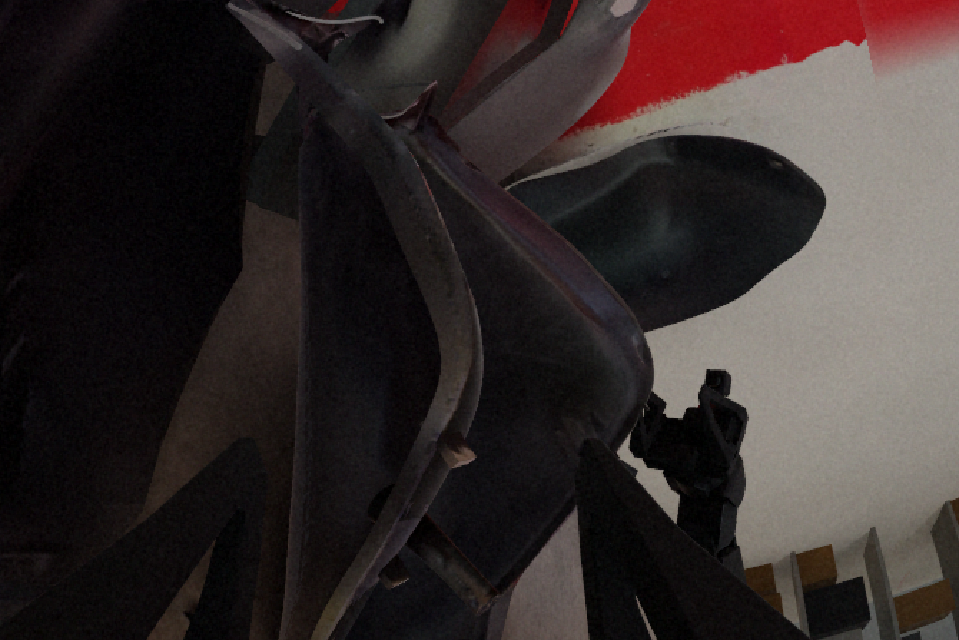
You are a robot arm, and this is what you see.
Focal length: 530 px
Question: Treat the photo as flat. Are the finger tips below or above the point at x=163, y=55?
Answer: below

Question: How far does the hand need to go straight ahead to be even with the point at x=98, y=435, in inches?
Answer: 5.1 in

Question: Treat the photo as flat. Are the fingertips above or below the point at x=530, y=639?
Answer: above

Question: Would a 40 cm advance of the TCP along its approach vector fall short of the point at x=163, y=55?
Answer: no

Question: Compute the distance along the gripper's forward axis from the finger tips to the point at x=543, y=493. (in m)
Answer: 0.209 m

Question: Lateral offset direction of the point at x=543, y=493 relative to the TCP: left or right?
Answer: right

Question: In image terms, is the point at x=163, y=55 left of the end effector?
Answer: yes

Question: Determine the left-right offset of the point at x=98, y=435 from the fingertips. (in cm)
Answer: left 23.7 cm

